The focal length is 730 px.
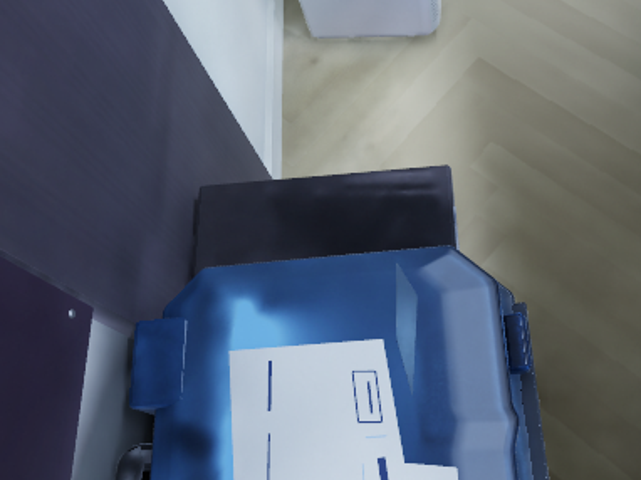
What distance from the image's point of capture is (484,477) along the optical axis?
0.472m

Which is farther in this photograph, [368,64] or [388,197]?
[368,64]

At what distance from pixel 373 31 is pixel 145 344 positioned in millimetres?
755

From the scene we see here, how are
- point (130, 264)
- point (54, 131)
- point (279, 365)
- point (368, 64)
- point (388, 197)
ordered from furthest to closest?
1. point (368, 64)
2. point (388, 197)
3. point (130, 264)
4. point (279, 365)
5. point (54, 131)

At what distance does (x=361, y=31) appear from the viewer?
3.779 ft

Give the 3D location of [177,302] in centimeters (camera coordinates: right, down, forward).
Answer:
(-10.8, 4.7, 56.4)

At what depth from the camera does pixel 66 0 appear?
1.649 feet

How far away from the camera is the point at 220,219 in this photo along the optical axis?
67.1 cm

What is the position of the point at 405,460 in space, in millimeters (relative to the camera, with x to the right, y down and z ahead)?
(57, 145, 483)

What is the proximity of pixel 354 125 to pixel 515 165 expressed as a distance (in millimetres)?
256

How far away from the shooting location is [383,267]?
53.7cm

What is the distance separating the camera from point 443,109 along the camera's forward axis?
110.0cm

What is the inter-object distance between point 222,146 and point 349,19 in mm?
431

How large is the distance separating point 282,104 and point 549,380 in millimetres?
584

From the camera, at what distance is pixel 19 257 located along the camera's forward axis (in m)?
0.430

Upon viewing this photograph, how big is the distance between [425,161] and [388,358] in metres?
0.609

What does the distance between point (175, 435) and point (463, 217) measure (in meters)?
0.616

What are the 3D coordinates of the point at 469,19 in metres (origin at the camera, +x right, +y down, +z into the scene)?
(0.241, -0.358, 1.151)

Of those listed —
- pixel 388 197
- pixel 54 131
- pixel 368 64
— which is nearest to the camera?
pixel 54 131

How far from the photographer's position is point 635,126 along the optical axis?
40.33 inches

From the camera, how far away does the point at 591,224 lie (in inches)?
38.85

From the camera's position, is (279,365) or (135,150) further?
(135,150)

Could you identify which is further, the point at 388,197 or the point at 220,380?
the point at 388,197
